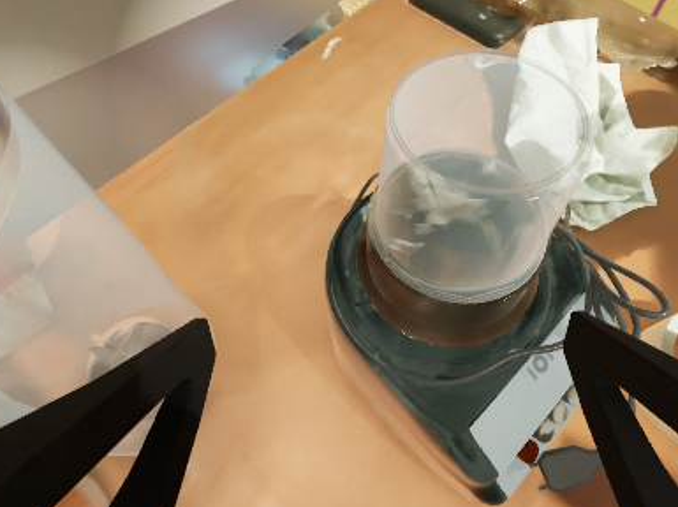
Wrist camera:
To fit around the clear blender cup at (453,131), the fingers should spread 2.6 inches.
Physically, the clear blender cup at (453,131) is about 4.0 inches in length.
The clear blender cup at (453,131) lies at roughly 5.4 inches from the camera.
Measured in 3D, the distance from the clear blender cup at (453,131) to the black phone at (460,7) is 19.1 inches.
